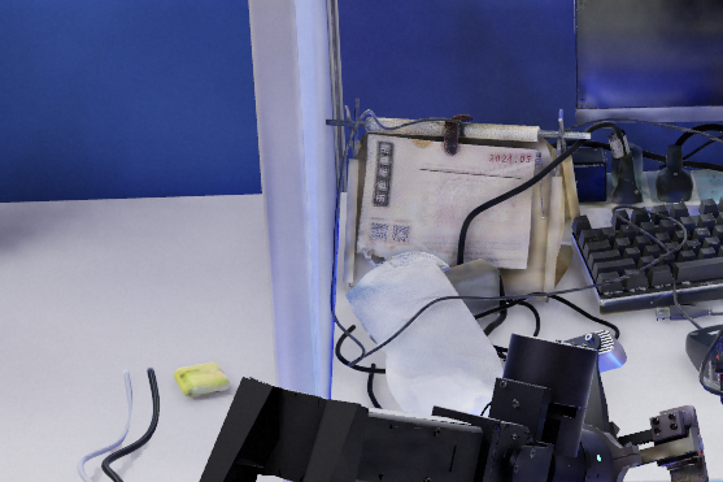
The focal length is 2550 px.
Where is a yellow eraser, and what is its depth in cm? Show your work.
Position in the image: (201, 373)
Edges: (177, 384), (225, 374)
Size in the image = sqrt((225 - 177)^2 + (384 - 374)^2) = 49 px
Actual size: about 4.2 cm
Depth = focal length * actual size / size in the image = 2550 * 4.2 / 49 = 218.6 cm
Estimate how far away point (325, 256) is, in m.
2.253
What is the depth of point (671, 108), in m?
2.384
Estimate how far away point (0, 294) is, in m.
2.404
